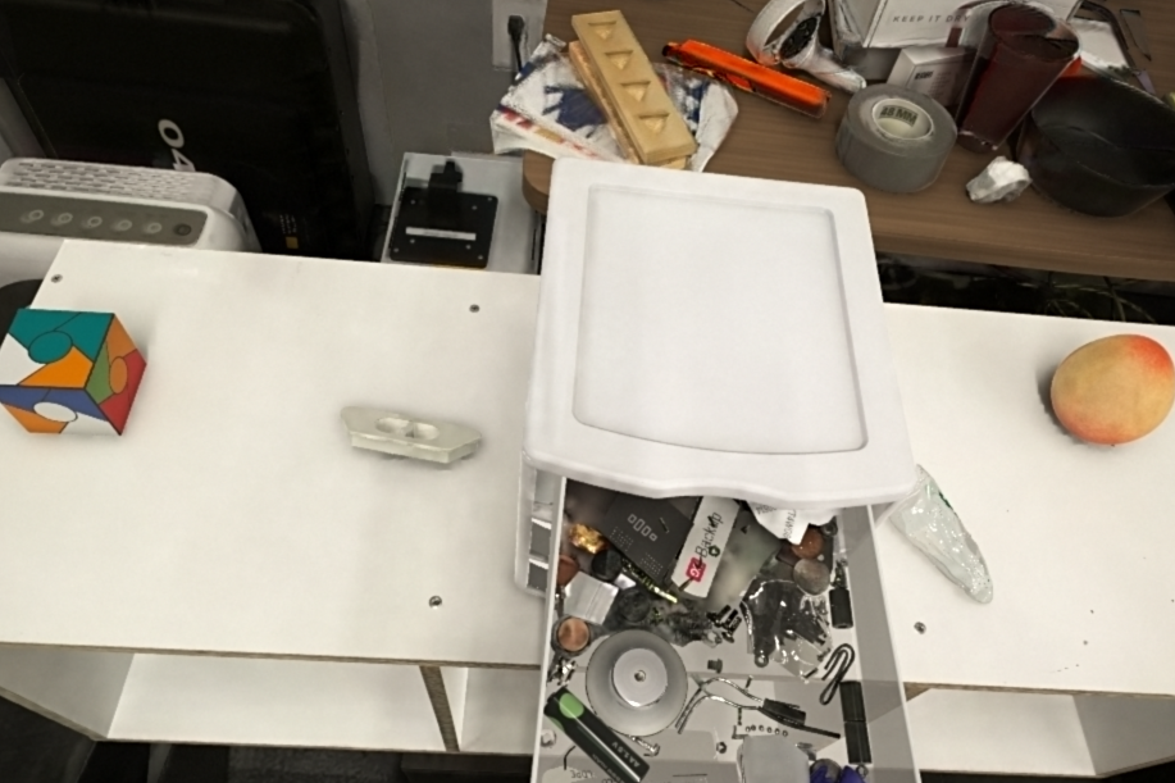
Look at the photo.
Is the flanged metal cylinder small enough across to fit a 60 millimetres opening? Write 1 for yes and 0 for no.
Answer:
1
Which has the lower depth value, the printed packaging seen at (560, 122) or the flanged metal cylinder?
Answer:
the flanged metal cylinder
